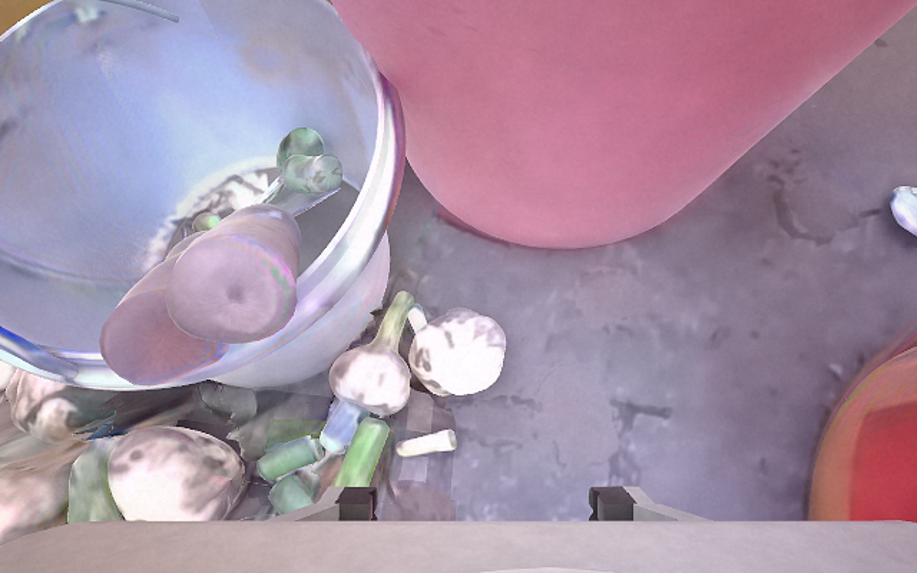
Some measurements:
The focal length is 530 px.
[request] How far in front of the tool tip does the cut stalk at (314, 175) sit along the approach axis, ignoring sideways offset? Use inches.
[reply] about 3.4 inches
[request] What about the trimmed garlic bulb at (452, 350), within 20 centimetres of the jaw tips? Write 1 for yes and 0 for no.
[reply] 1
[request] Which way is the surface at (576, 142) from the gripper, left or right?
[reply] right
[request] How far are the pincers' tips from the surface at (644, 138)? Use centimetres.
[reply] about 13.9 centimetres
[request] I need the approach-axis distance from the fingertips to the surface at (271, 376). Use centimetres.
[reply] about 10.1 centimetres
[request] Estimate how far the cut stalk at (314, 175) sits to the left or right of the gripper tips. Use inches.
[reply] left by 3.0 inches
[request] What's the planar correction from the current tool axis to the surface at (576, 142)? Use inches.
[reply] right by 1.4 inches; up by 4.9 inches
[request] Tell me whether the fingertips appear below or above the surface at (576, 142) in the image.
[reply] below
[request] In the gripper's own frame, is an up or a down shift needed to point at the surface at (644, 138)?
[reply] up
